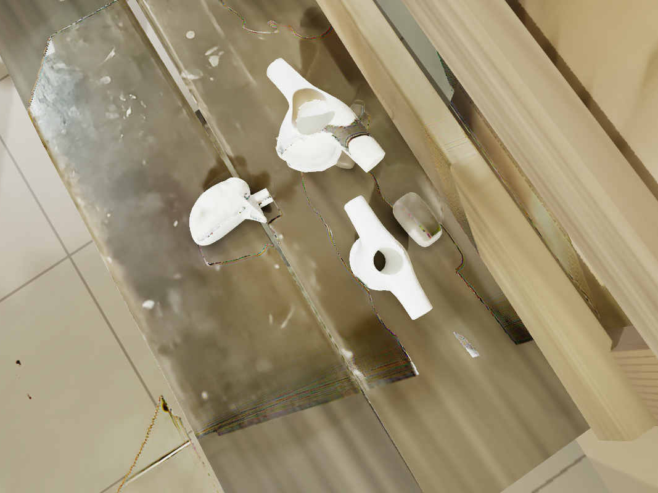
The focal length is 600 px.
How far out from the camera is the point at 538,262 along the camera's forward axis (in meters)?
0.60

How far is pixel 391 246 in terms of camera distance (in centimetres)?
59.1

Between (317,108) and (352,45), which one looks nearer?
(317,108)

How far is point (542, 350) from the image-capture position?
0.64 meters

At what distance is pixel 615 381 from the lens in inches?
22.63

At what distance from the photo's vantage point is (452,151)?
0.63 metres

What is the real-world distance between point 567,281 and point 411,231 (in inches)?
7.51

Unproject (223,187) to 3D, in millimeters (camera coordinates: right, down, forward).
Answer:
(-130, -73, 738)

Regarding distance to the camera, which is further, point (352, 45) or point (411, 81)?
point (352, 45)

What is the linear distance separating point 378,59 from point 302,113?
105 millimetres

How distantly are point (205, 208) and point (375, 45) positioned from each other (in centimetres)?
27.7

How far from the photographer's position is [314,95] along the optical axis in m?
0.62

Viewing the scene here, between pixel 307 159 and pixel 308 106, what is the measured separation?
0.204 feet

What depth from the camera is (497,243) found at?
2.010ft

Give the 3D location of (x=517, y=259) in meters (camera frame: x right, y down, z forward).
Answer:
(0.189, 0.013, 0.602)

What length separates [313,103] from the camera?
62.6 cm

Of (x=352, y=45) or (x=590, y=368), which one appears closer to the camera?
(x=590, y=368)

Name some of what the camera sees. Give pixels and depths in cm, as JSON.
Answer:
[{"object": "small rounded block", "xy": [422, 234], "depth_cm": 71.2}]
